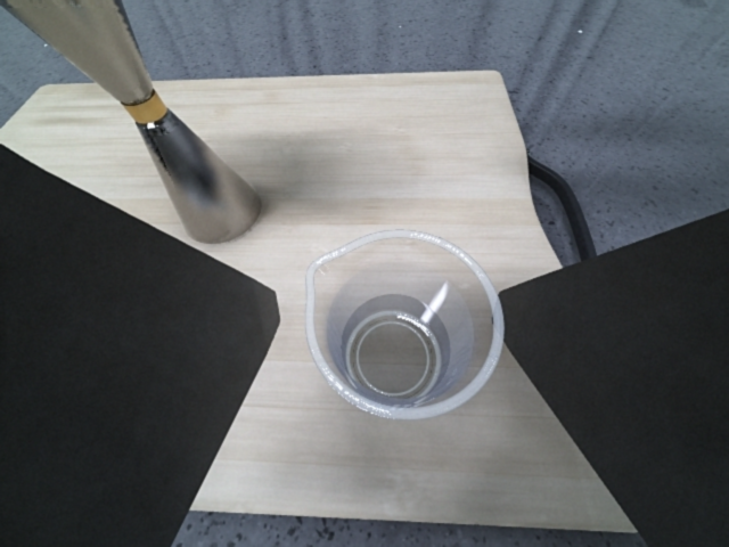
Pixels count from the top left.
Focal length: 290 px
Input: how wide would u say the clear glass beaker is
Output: Approximately 4.8 centimeters.
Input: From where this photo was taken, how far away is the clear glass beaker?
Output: Approximately 10.8 centimeters.
